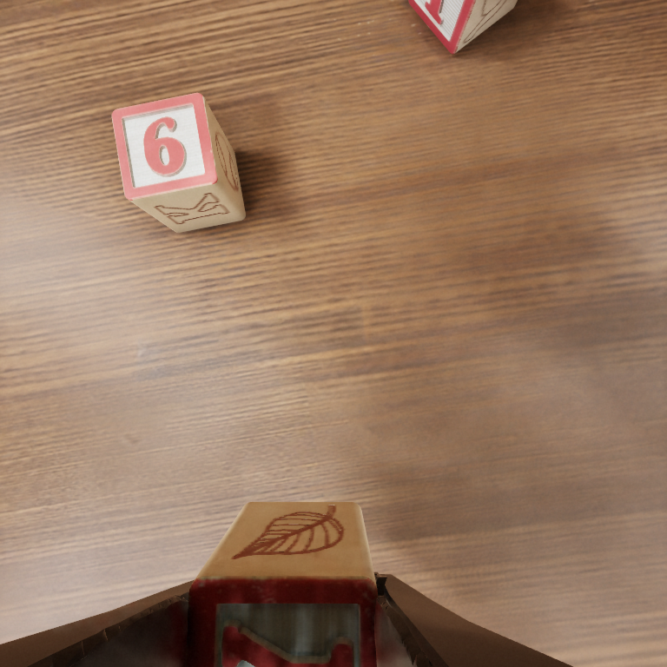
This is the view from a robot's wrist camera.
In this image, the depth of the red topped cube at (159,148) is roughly 10.1 centimetres.
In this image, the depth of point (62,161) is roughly 13.3 centimetres.
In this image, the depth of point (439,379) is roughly 12.6 centimetres.
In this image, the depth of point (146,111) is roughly 10.1 centimetres.
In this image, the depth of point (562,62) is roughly 12.9 centimetres.
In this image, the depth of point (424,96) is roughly 13.0 centimetres.
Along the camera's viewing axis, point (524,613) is 12.2 centimetres out.
